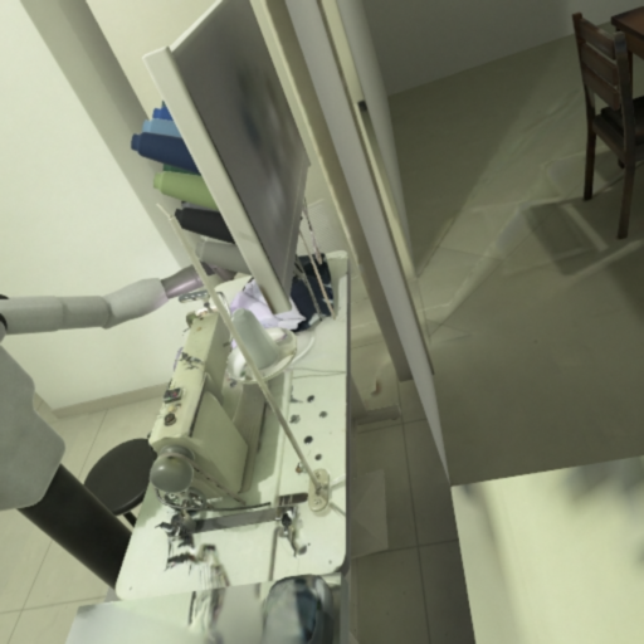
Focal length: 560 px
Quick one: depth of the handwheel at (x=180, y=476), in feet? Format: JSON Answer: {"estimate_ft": 3.6}
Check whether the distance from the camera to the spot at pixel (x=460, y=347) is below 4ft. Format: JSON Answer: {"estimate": false}
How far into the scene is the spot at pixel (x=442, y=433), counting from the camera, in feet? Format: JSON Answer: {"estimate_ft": 7.1}
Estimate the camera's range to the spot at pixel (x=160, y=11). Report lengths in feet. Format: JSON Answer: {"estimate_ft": 6.8}
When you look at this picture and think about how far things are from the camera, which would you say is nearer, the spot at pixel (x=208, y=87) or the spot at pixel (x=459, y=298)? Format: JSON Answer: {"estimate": "spot at pixel (x=208, y=87)"}
